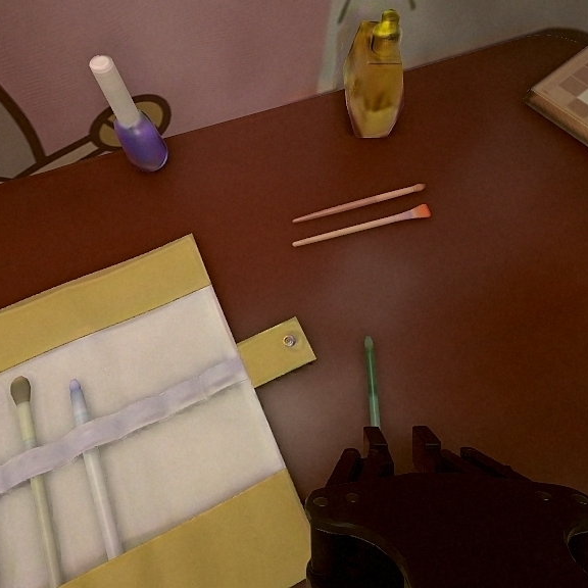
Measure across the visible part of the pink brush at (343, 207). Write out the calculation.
Physical size ≈ 10.8 cm
Endpoints: (292, 221), (425, 185)
Apparent size = √((425 − 292)² + (221 − 185)²) = 138 px
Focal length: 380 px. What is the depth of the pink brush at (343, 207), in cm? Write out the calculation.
Depth = focal length × physical size / apparent size = 380 × 10.8 / 138 = 29.7 cm
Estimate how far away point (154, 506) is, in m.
0.213
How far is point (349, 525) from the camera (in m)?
0.108
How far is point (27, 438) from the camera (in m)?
0.221
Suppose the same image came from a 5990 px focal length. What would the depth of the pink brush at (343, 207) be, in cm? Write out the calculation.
Depth = focal length × physical size / apparent size = 5990 × 10.8 / 138 = 468.8 cm
